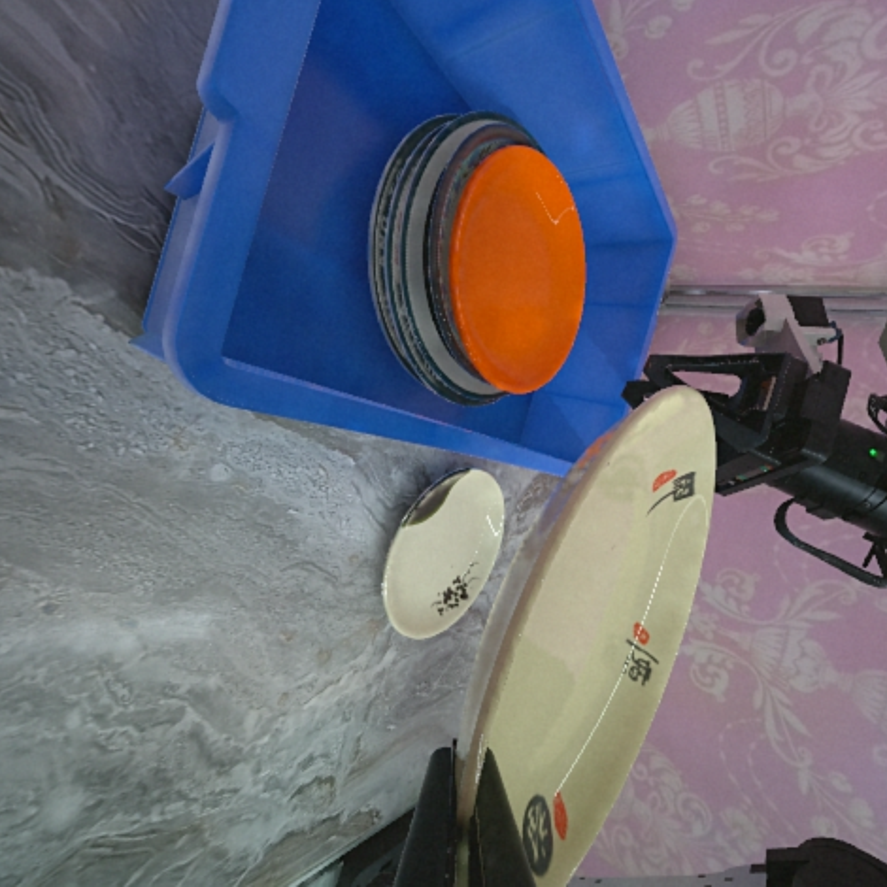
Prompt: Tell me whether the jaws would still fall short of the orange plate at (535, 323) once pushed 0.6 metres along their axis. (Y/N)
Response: N.

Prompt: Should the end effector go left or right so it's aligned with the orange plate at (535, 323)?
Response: right

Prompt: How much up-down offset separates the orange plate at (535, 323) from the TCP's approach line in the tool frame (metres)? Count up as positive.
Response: +0.073

